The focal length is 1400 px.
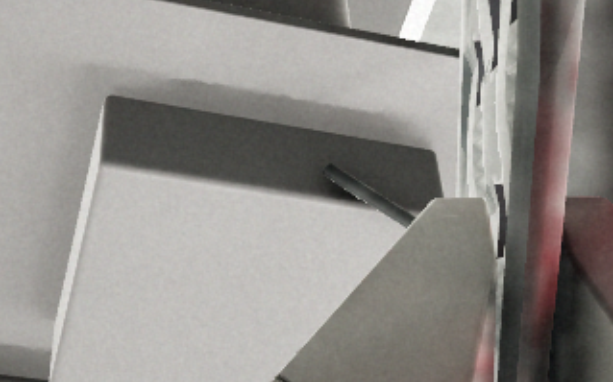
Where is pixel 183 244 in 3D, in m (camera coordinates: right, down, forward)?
(-0.042, 0.018, 0.477)

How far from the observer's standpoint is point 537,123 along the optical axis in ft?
0.250

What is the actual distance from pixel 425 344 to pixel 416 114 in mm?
418

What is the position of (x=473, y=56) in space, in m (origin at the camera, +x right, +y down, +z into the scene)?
(0.016, -0.013, 0.137)

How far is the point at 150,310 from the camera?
49.8 cm

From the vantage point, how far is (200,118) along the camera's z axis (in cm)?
48.1

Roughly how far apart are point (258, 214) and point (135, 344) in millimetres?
78

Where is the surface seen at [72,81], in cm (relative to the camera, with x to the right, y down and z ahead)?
(-7.9, -3.7, 47.5)

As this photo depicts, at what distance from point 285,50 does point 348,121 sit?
3.9 centimetres

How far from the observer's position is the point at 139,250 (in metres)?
0.477

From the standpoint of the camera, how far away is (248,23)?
463 millimetres

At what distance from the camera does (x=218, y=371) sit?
52.2 cm

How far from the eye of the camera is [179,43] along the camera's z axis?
0.467 metres

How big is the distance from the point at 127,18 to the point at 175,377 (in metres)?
0.141

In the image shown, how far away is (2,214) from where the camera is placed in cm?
51.4

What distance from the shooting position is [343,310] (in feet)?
0.274
